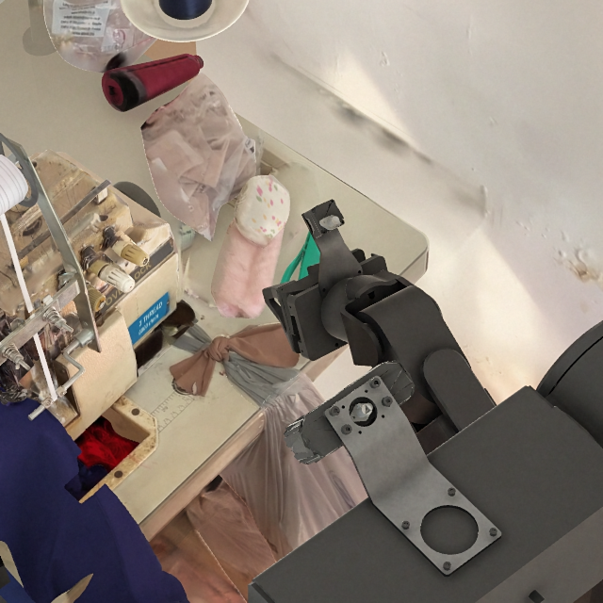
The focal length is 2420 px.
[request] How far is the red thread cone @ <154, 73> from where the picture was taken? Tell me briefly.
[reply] Estimated at 2.46 m.
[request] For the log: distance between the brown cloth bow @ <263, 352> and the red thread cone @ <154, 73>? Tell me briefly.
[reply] Just about 0.35 m.
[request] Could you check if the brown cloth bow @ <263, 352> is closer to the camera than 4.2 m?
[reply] Yes
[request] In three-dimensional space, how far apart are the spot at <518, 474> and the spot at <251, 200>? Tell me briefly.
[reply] ~0.74 m
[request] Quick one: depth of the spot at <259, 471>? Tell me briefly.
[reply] I'd say 2.36 m.
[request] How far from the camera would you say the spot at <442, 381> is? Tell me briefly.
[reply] Maybe 2.08 m.
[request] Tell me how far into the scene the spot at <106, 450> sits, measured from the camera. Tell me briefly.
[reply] Roughly 2.26 m from the viewpoint.
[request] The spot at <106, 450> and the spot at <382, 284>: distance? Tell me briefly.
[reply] About 0.32 m, straight-line.
